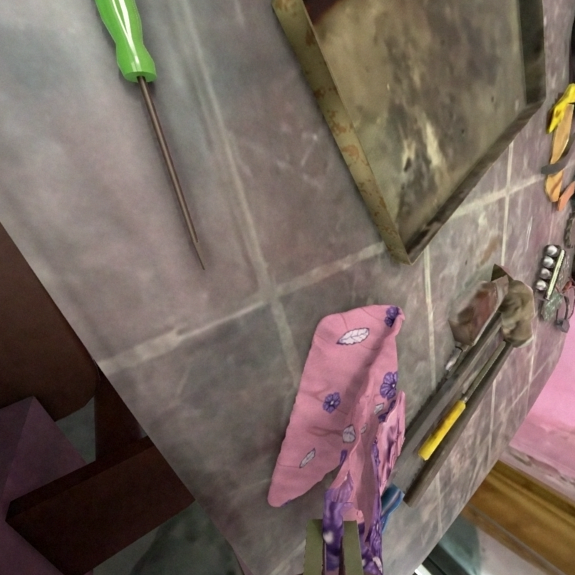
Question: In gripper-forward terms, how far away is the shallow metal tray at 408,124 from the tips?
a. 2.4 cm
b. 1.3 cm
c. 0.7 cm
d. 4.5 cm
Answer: d

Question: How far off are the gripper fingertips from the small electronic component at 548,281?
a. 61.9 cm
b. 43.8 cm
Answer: b

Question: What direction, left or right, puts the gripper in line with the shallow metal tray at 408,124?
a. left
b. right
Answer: b

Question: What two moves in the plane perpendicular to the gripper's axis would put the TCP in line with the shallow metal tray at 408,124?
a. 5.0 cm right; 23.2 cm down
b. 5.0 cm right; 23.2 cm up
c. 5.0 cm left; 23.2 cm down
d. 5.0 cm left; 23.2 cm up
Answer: b

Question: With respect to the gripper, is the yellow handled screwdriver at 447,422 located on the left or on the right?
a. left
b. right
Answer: b

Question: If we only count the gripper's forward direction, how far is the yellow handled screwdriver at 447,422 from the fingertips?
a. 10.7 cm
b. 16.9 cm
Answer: b

